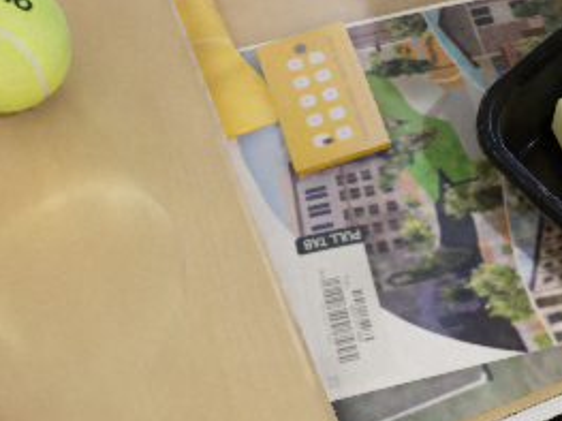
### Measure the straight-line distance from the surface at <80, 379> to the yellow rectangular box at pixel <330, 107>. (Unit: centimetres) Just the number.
18.7

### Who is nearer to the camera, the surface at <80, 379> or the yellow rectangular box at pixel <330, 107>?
surface at <80, 379>

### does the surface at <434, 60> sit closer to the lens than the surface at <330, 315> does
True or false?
False

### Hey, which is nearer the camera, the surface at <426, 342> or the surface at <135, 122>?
surface at <426, 342>

